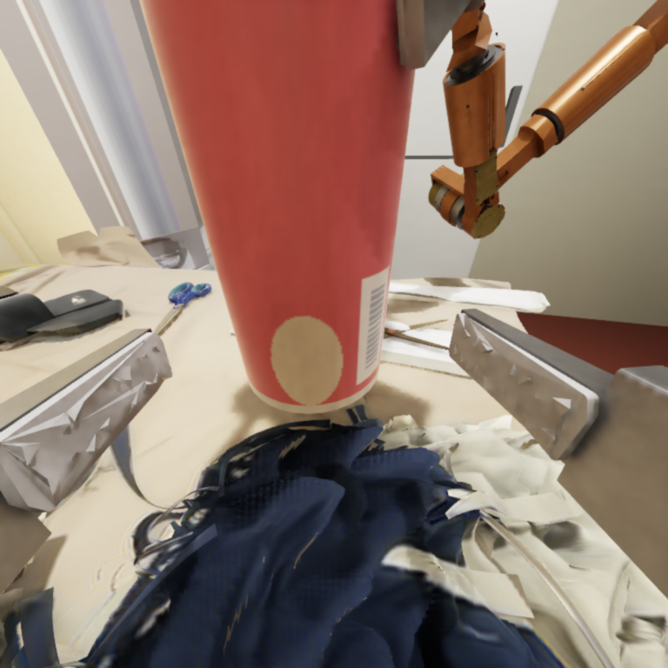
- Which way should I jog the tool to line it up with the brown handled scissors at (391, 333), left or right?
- right
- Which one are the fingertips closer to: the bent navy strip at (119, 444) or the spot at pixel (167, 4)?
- the spot at pixel (167, 4)
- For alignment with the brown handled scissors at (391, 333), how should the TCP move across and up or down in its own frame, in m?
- 0.11 metres right and 0.11 metres down
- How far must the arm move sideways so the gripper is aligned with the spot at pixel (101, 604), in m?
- 0.13 metres left
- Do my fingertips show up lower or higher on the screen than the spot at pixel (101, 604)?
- higher
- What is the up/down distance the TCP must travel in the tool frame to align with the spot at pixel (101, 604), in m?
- 0.17 metres down
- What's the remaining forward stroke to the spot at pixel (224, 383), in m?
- 0.18 metres
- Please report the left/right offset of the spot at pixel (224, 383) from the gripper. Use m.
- 0.11 metres left
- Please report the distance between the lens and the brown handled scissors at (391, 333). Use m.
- 0.34 metres
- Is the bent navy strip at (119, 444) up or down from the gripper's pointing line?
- down
